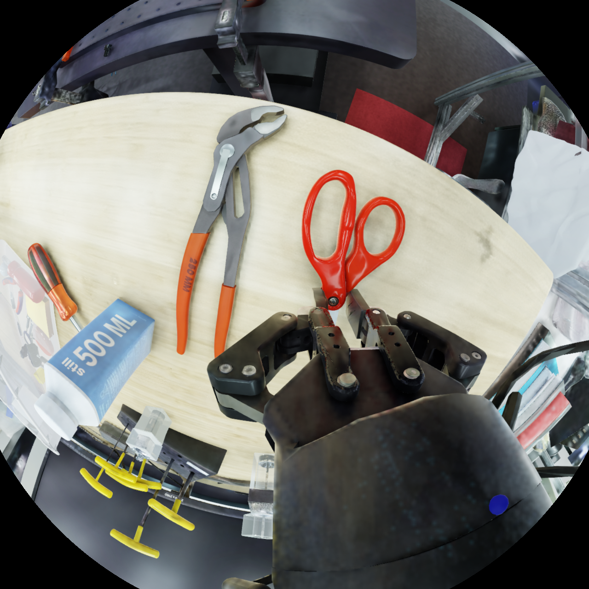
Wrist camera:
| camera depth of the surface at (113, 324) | 169 mm |
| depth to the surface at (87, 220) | 161 mm |
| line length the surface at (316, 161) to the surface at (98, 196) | 209 mm |
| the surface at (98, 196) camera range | 152 mm |
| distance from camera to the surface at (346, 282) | 163 mm |
